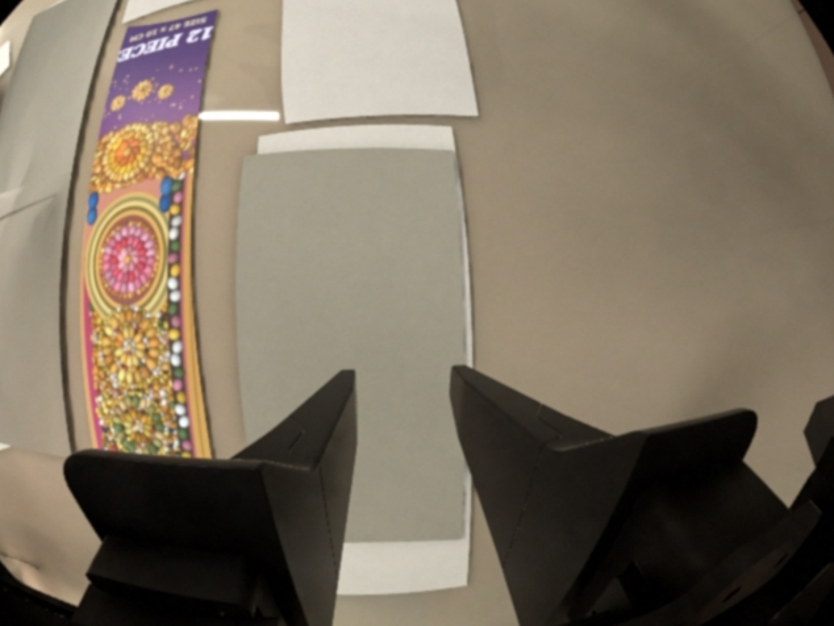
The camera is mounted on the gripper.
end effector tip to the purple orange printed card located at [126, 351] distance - 211 mm
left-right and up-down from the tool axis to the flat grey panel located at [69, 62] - 278 mm left, 205 mm up
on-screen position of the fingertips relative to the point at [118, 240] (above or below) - below
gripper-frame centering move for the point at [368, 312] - 8 mm left, 19 mm down
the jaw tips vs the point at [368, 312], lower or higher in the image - lower
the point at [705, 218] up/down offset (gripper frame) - 59 mm up
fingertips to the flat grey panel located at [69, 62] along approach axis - 198 mm
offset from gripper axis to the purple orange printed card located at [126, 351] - 173 mm left, 41 mm down
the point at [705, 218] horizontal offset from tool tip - 288 mm right
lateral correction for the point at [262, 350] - 73 mm left
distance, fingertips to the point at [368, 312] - 122 mm
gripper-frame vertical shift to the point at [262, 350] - 40 mm down
